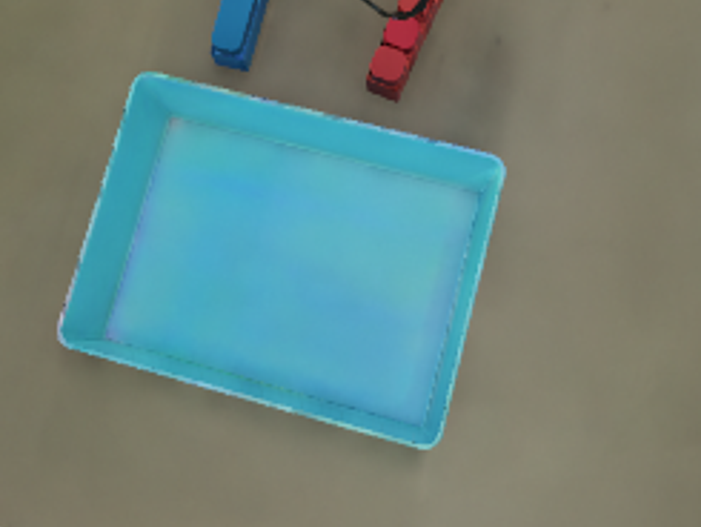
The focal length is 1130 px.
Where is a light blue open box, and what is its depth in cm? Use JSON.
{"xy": [253, 262], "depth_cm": 102.6}
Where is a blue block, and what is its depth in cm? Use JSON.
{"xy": [230, 52], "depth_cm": 102.4}
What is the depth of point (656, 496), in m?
0.949
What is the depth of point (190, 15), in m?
1.087
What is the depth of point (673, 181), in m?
1.004
